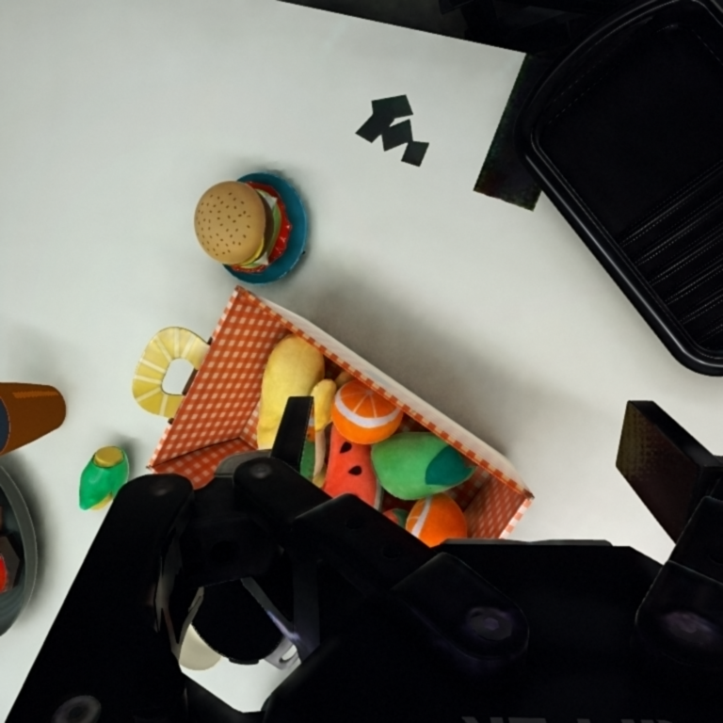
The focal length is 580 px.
Question: depth from camera for the toy hamburger at <222, 238>
Answer: 18.6 inches

Question: What's the distance from my viewpoint to the spot at pixel <442, 402>?
Answer: 19.3 inches

Question: Is the spot at pixel <408, 260> at less than 8 inches from the camera?
Answer: no

Question: Between the spot at pixel <666, 285> and the spot at pixel <256, 675>, which is at greater depth?
Answer: the spot at pixel <256, 675>

